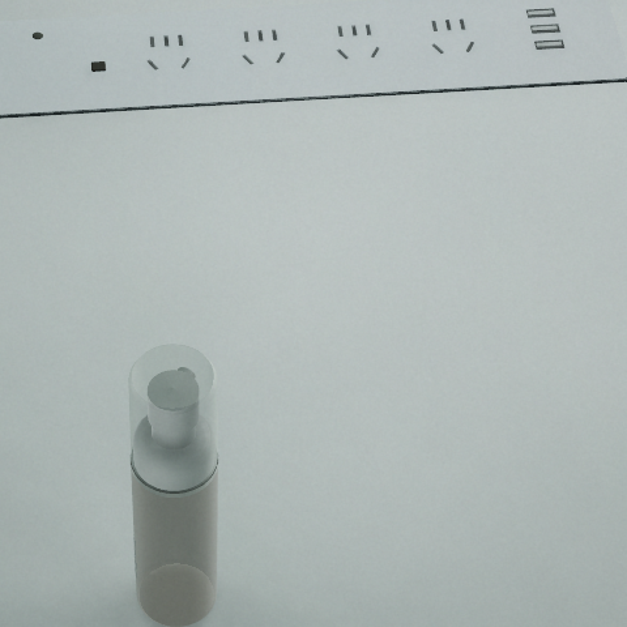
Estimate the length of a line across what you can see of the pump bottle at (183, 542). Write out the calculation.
Real size ≈ 2.9 cm
Endpoints: (133, 544), (216, 542)
Size in the image = √((216 − 133)² + (544 − 542)²) = 83 px
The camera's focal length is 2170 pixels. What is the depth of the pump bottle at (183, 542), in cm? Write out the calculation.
Depth = focal length × real size / size in the image = 2170 × 2.9 / 83 = 75.8 cm
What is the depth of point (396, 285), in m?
0.881
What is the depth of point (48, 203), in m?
0.910
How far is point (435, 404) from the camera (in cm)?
84.2
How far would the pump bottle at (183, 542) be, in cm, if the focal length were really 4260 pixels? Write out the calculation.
Depth = focal length × real size / size in the image = 4260 × 2.9 / 83 = 148.8 cm
